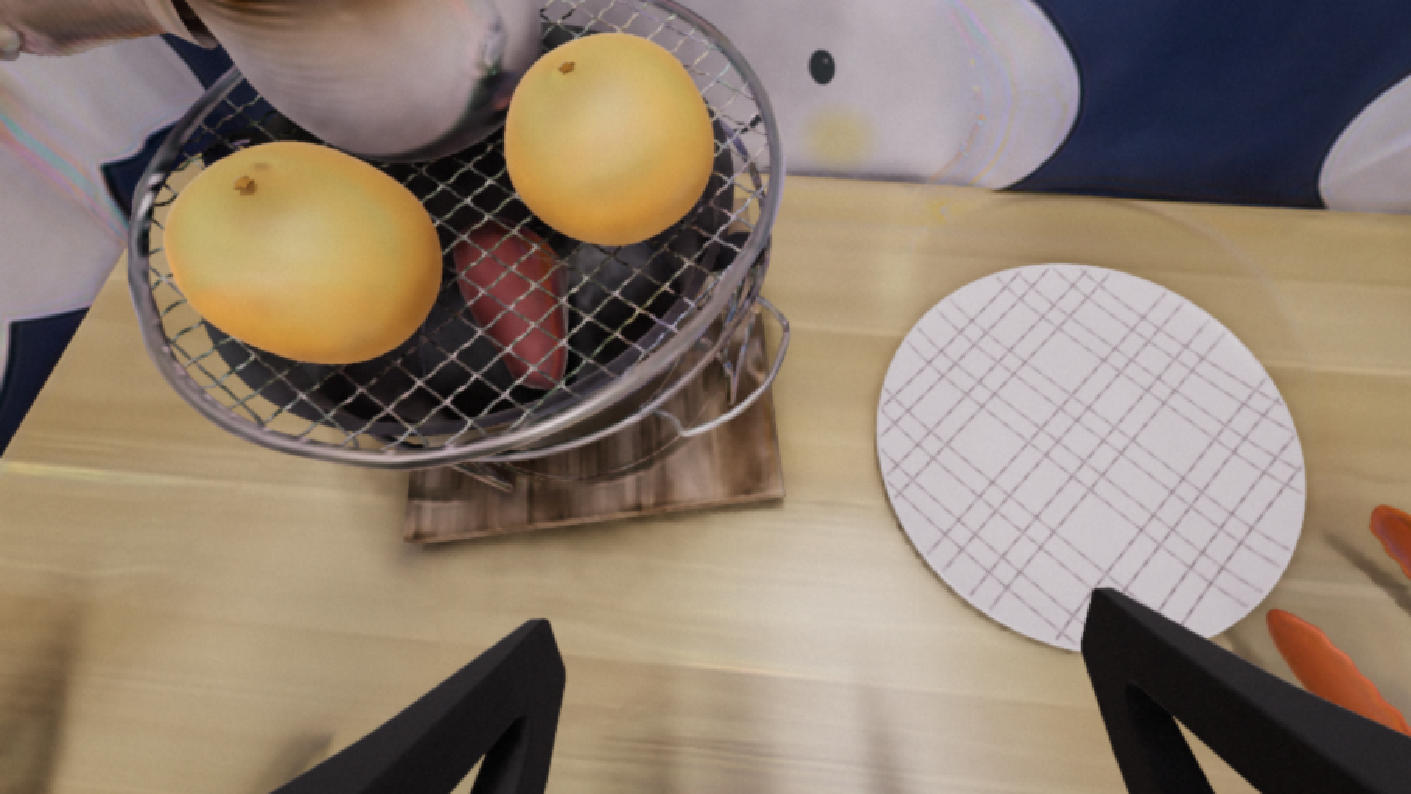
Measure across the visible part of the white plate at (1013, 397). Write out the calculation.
Real span: about 25.2 cm
Edges: (882, 477), (1295, 432)
Apparent span = sqrt((1295 - 882)^2 + (477 - 432)^2) = 415 px
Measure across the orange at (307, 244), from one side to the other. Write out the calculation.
Real span: about 6.7 cm
Edges: (256, 347), (351, 157)
Apparent span = sqrt((351 - 256)^2 + (347 - 157)^2) = 212 px
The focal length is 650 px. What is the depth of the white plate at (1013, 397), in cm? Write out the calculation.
Depth = focal length * real span / apparent span = 650 * 25.2 / 415 = 39.5 cm
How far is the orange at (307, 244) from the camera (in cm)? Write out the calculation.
Depth = focal length * real span / apparent span = 650 * 6.7 / 212 = 20.5 cm
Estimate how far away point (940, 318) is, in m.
0.43
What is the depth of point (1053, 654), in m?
0.36
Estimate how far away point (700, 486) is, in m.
0.37
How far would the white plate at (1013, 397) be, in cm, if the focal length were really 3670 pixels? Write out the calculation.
Depth = focal length * real span / apparent span = 3670 * 25.2 / 415 = 222.9 cm
